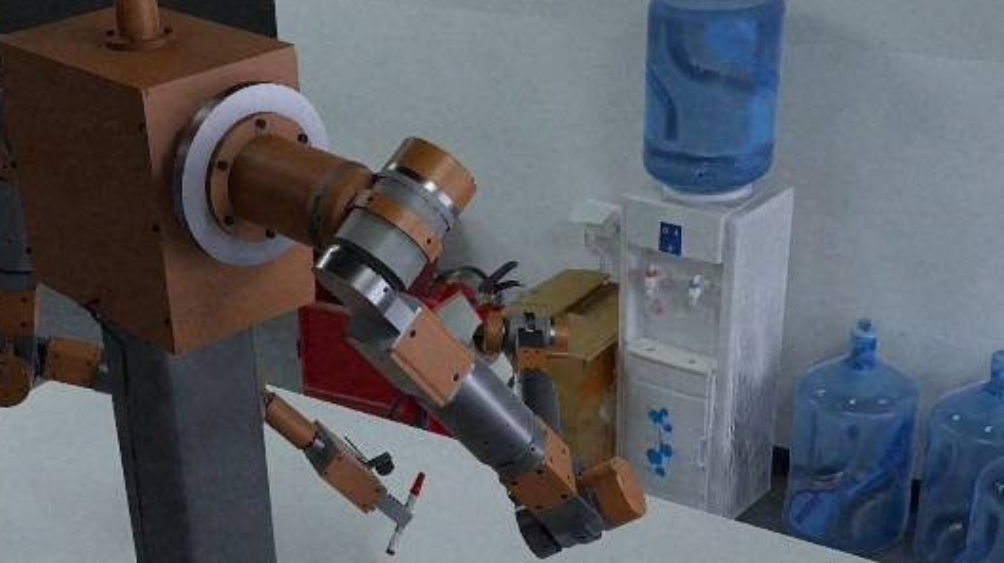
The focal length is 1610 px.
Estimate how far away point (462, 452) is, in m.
2.640
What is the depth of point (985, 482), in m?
3.154
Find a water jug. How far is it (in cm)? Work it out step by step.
Position in the image: (839, 433)
Opposite edges: (791, 429), (916, 442)
Apparent size = sqrt((916 - 791)**2 + (442 - 429)**2) = 126 px
True size ~ 26.1 cm
Distance from the camera = focal length * true size / apparent size = 1610 * 26.1 / 126 = 333.5 cm
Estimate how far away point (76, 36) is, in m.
1.557
